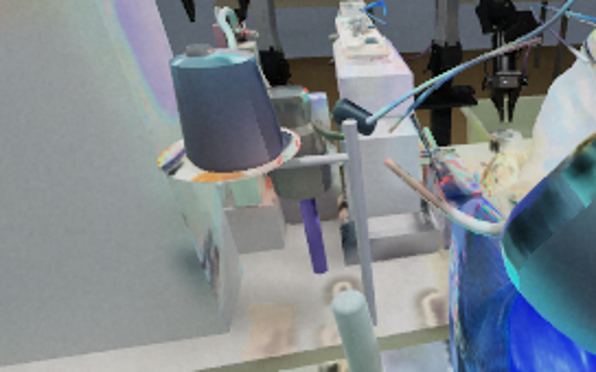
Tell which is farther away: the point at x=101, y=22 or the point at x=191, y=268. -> the point at x=191, y=268
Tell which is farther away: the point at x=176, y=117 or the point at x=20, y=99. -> the point at x=176, y=117
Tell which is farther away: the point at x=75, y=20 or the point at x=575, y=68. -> the point at x=575, y=68
